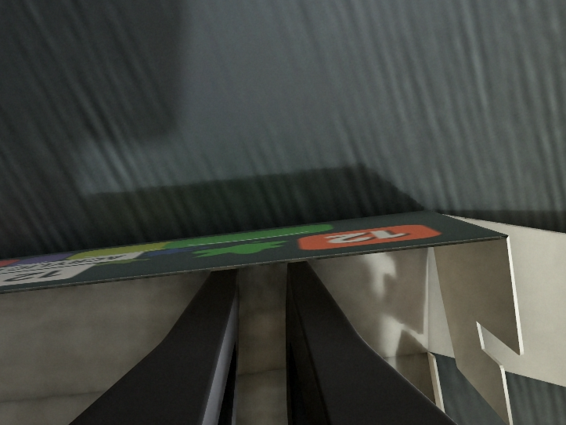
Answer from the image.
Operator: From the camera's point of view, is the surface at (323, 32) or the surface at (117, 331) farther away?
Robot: The surface at (117, 331)
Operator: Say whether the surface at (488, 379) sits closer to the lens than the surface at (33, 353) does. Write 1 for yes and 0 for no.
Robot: 1
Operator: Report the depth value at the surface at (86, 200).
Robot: 11.3 cm
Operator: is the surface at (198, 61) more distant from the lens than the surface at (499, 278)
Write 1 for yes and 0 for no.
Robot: 1
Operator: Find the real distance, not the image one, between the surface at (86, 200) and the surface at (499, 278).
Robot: 7.0 cm
